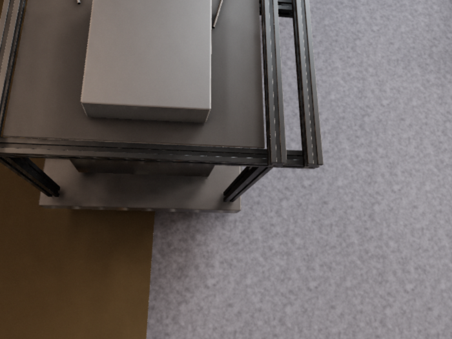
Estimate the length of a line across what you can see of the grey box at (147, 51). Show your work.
Real span ~ 22.9 cm
Opposite edges: (87, 48), (211, 55)
Span in the image = sqrt((211 - 87)**2 + (55 - 48)**2) = 124 px
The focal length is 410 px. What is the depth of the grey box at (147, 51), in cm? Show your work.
Depth = focal length * real span / span in the image = 410 * 22.9 / 124 = 75.7 cm
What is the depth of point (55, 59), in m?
0.81
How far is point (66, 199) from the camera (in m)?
1.19
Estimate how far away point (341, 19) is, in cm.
181.3
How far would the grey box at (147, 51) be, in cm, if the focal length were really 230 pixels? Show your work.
Depth = focal length * real span / span in the image = 230 * 22.9 / 124 = 42.5 cm
